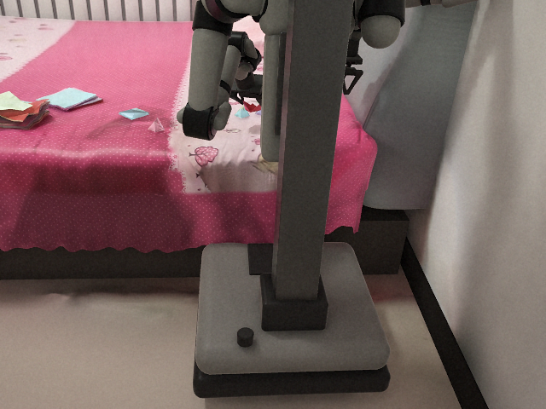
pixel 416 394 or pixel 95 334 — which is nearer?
pixel 416 394

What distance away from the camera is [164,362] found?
1382 mm

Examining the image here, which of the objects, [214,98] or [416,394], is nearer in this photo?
[214,98]

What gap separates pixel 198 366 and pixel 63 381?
39.7 cm

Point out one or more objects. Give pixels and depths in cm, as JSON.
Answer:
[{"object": "light blue paper sheet", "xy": [72, 95], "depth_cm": 172.8}, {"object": "pale green paper sheet", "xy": [10, 102], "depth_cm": 154.8}]

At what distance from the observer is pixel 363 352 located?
119.8cm

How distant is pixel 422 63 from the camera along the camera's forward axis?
1.350 metres

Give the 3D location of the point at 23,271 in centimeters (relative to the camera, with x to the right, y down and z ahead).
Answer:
(-81.1, 21.8, 163.4)

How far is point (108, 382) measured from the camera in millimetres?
1317

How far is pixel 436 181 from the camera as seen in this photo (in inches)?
59.79

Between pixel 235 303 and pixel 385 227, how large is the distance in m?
0.619

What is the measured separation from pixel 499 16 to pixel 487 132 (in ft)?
0.870

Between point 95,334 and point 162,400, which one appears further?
point 95,334

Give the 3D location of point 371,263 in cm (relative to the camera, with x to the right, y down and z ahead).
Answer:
(34.0, 20.5, 173.8)

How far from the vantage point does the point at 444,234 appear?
4.764 ft

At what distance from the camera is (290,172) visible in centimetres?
102.1

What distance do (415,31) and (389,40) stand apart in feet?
1.168

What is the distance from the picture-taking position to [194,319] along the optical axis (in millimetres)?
1533
